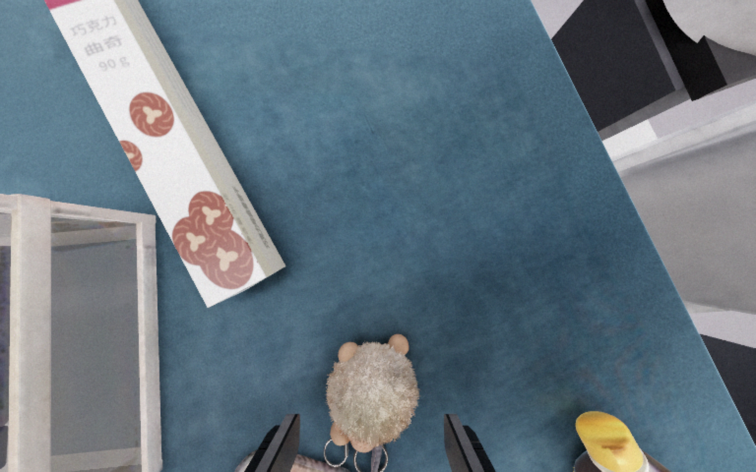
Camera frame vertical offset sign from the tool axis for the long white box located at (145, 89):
up
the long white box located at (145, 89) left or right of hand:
left
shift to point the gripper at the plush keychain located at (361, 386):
left by 0.7 cm / up by 1.7 cm
